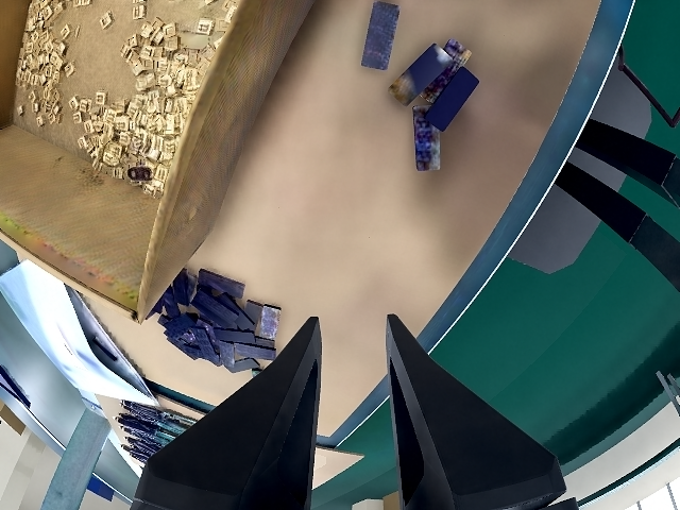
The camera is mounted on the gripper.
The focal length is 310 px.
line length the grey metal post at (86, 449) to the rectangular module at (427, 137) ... 54.3 cm.
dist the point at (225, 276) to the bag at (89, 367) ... 19.5 cm.
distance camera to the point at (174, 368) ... 22.1 cm.
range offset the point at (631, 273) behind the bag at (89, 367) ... 80.9 cm.
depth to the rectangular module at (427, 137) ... 11.8 cm.
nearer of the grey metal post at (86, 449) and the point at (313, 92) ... The point at (313, 92).
